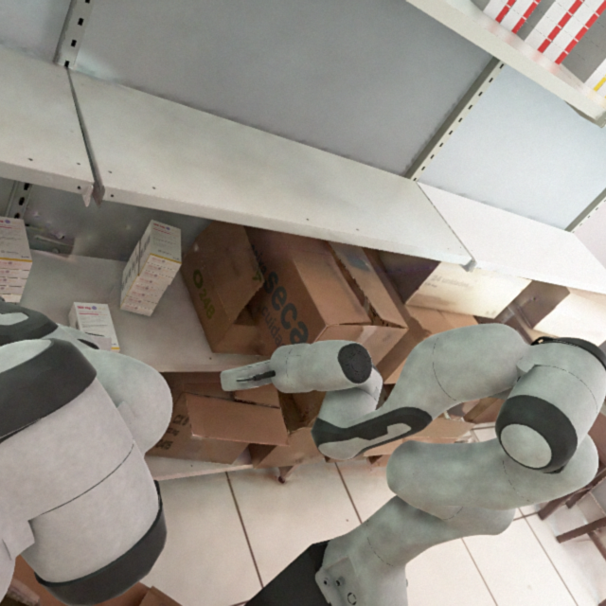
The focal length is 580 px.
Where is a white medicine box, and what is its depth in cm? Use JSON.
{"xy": [10, 256], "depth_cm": 113.3}
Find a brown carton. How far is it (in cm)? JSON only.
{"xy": [211, 277], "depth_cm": 143.3}
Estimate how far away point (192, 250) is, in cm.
151.0
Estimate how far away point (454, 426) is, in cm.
205.1
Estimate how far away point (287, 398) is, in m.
2.11
